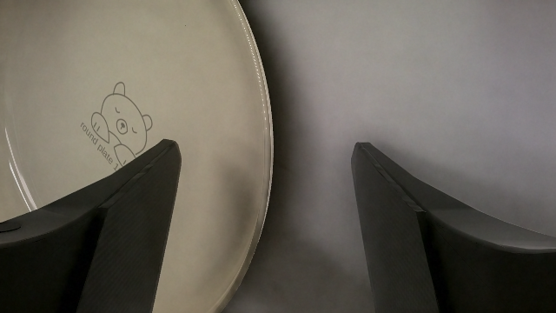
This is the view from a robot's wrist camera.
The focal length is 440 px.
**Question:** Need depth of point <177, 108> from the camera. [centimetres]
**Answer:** About 19.3 centimetres from the camera.

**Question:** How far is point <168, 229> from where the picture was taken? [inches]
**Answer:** Approximately 5.5 inches.

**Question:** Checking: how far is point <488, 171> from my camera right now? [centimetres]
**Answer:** Around 14.0 centimetres.

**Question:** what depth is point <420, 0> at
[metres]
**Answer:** 0.142 metres.

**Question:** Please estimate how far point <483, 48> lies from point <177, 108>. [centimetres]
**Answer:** Roughly 12.3 centimetres in a straight line.

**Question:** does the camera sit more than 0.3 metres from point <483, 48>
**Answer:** no

